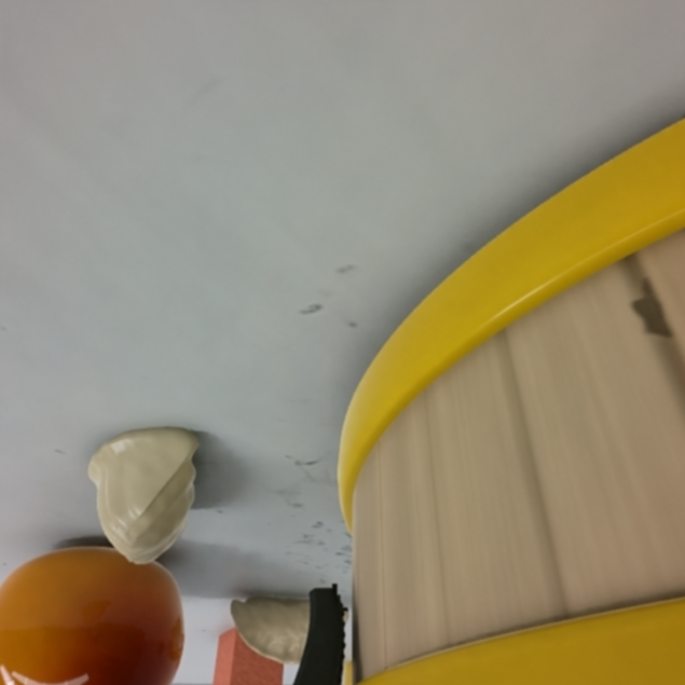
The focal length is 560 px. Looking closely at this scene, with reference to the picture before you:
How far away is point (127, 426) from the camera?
15.2cm

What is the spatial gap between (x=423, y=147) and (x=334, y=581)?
0.775 ft

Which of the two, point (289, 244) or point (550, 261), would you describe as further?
point (289, 244)

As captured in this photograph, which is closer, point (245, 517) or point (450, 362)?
point (450, 362)

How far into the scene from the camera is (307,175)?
0.288ft

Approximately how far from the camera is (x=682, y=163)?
6.4 centimetres

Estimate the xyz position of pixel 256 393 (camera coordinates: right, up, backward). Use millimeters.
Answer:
(-21, -13, -138)

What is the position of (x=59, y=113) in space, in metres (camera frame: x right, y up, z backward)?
(-0.041, 0.033, -0.080)

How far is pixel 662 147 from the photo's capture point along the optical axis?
0.218 feet

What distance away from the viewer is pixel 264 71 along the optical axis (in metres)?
0.075

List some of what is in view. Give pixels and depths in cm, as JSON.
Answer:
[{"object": "beige dumpling", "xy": [161, 464], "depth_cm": 14.9}]

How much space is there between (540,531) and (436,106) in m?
0.057

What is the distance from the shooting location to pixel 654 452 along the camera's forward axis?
0.178 feet

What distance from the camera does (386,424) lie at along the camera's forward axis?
9.8 cm

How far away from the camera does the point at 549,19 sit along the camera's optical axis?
69 mm

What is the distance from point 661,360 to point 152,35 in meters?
0.072

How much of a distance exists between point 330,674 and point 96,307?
0.081 m

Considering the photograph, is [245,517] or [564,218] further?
[245,517]
